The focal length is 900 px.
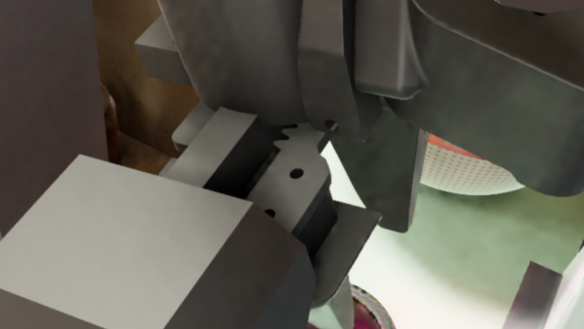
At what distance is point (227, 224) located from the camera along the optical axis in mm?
168

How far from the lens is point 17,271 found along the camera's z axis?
0.172m

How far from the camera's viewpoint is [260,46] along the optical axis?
0.182 metres

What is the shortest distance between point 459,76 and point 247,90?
4.9 cm

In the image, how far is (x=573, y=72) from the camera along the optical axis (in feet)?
0.502

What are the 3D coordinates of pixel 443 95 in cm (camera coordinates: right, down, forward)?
(2.9, -1.3, 16.9)

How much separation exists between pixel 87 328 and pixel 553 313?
1.034ft

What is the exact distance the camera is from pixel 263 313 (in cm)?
16.4

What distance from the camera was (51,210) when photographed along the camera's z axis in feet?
0.595

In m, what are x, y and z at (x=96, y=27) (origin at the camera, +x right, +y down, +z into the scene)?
(-0.218, -0.153, 1.029)

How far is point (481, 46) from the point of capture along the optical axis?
15.6 cm

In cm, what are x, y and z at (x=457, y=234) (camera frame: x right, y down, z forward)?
(8.6, 3.7, 46.5)

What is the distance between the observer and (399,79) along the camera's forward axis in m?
0.168

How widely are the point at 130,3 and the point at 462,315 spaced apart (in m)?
0.635

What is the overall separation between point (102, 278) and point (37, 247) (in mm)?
18

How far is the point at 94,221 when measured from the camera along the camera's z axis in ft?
0.579

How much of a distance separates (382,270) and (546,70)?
0.997 feet
